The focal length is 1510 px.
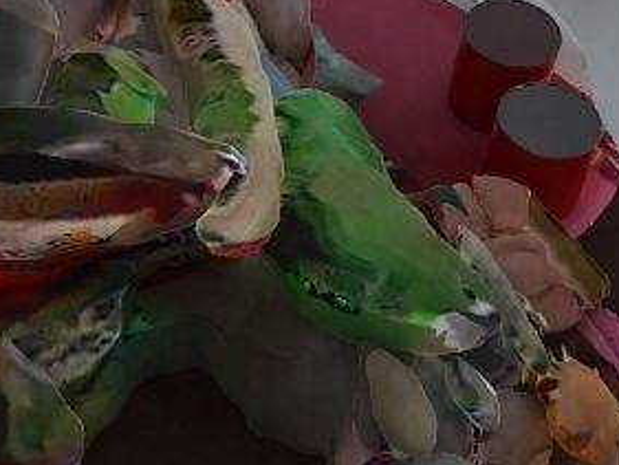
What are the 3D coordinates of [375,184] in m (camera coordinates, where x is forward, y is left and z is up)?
(0.854, -0.037, 0.027)

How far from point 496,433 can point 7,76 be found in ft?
1.094

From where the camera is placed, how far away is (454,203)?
90.9 centimetres

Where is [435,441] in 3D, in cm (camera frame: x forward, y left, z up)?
(78.0, -6.4, -10.7)

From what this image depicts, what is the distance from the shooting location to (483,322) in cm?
79.3

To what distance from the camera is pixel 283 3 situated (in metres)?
1.010

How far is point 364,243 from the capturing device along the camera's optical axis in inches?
31.83

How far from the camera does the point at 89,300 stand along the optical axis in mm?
813

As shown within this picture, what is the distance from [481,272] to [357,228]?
7.6 cm

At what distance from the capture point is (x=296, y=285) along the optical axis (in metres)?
0.794

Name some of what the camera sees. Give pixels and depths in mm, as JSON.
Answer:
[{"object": "long curved cream roll", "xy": [241, 221], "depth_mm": 755}]

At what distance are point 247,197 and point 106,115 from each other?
115mm

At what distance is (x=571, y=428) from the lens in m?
0.833

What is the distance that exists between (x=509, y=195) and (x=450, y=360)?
169 mm

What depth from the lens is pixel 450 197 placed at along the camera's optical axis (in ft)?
2.996
